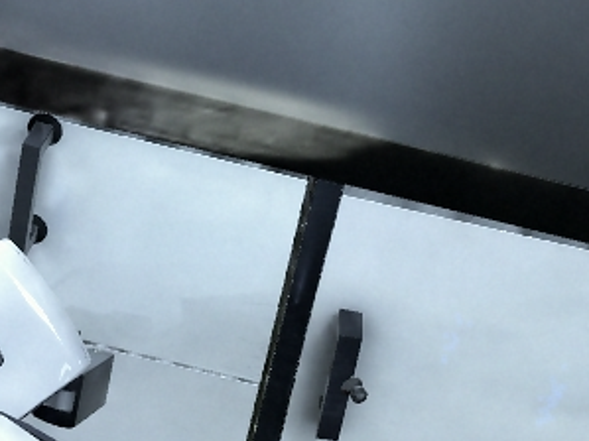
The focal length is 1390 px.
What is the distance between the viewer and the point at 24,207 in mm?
826

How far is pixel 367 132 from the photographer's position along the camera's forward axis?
796 mm

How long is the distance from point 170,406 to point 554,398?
10.09 inches

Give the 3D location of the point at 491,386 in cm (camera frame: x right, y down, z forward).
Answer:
(12.6, 10.6, 88.8)

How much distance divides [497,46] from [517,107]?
77 mm

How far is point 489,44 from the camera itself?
917mm

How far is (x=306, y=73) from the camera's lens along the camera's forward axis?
0.84 metres

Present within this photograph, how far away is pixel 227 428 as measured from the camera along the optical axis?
94.4 cm

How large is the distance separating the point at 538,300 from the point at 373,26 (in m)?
0.21

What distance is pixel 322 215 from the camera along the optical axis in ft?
2.73

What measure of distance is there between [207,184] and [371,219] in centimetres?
10.0

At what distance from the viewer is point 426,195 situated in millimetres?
810

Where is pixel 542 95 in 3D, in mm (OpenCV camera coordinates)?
(155, -78, 874)

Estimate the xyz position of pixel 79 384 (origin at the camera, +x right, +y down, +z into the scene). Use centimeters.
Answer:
(-9.9, 7.6, 64.2)

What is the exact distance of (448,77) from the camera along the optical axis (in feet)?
2.85

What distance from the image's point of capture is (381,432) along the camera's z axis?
92.3 centimetres

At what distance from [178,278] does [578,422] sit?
10.77 inches

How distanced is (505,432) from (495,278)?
0.12 metres
